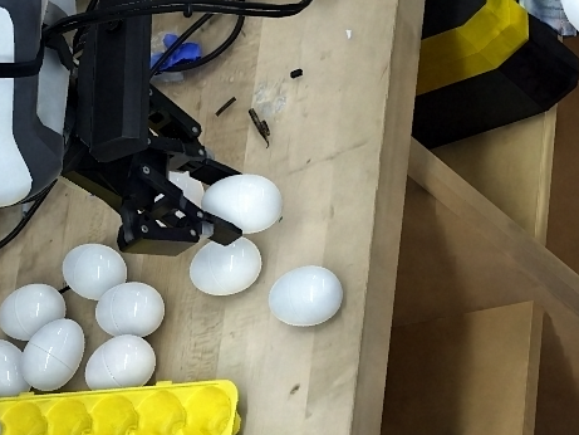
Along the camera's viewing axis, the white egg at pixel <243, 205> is 2.22 m out.
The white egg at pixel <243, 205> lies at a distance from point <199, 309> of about 0.15 m.
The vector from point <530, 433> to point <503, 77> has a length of 0.32 m.
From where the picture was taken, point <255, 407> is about 2.26 m away.
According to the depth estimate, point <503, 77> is 2.58 m from the camera.
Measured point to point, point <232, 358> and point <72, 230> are 0.24 m apart.
